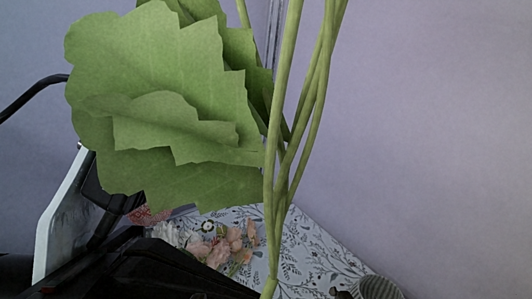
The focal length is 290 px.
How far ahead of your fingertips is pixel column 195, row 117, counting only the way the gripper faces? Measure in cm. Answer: Approximately 2.1 centimeters.
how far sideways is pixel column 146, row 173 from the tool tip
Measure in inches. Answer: About 1.6 inches to the left.
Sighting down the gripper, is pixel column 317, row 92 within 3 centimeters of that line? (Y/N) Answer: N.
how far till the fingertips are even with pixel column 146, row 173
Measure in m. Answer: Around 0.018 meters forward.
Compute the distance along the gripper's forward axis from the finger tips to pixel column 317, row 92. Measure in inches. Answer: 1.5 inches more.
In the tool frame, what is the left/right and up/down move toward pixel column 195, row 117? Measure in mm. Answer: It's 23 millimeters to the left and 59 millimeters up in the gripper's frame.
